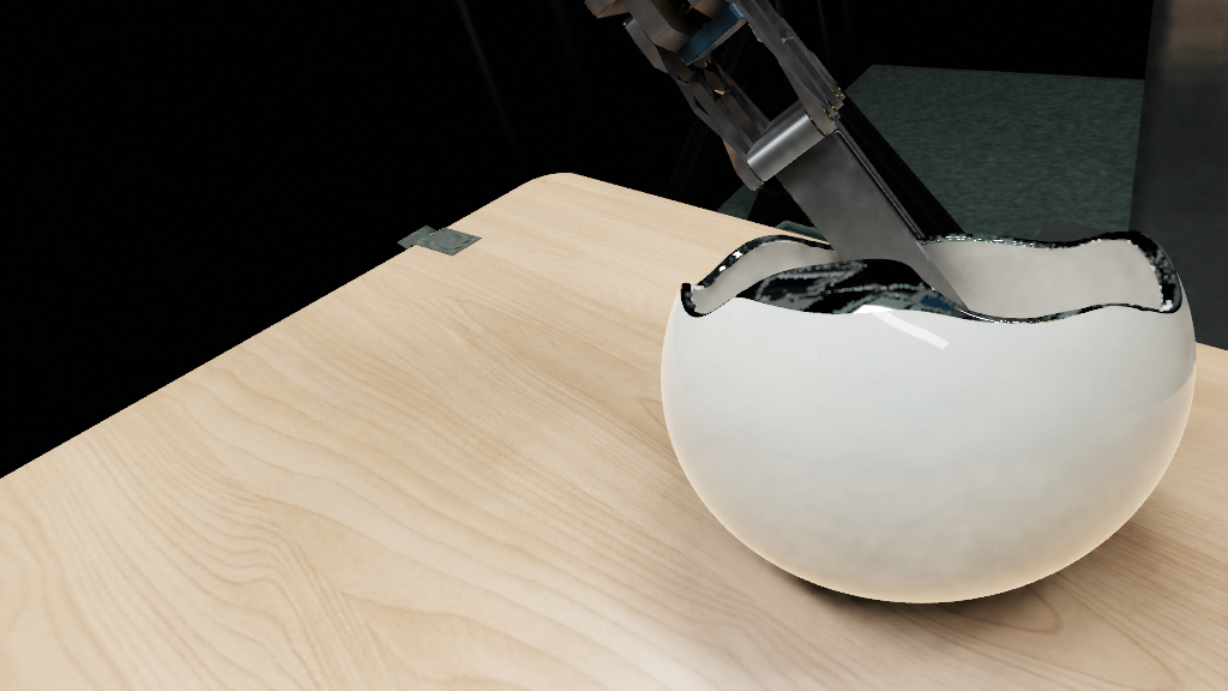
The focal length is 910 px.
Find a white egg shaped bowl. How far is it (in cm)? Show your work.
Location: (1005, 491)
Opposite edges: (665, 420), (1188, 415)
Apparent size = √((1188 − 665)² + (420 − 415)²) = 523 px
Physical size ≈ 12.3 cm
Distance from the camera = focal length × physical size ÷ apparent size = 910 × 12.3 ÷ 523 = 21.4 cm
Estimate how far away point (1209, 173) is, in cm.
49.3
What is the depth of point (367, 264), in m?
1.52
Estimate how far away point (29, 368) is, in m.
1.26
